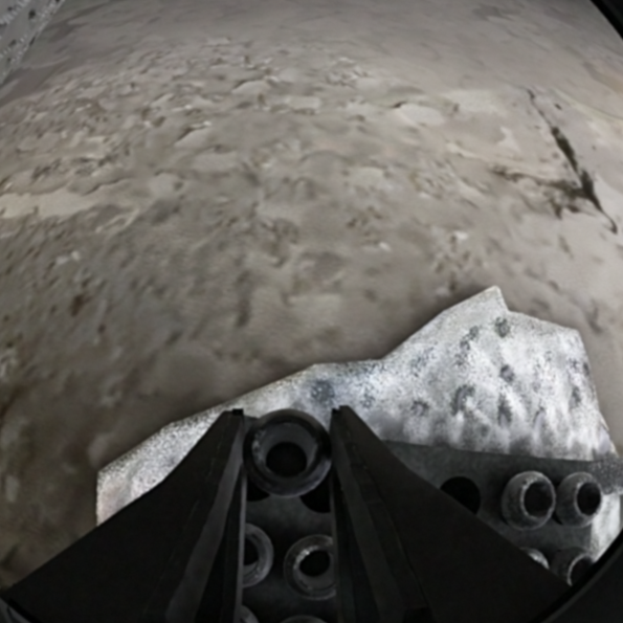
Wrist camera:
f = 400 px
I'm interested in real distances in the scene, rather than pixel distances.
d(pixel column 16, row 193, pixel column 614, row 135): 543 mm
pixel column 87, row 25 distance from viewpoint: 393 mm
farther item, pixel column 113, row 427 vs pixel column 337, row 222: pixel column 337, row 222
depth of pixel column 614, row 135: 314 mm
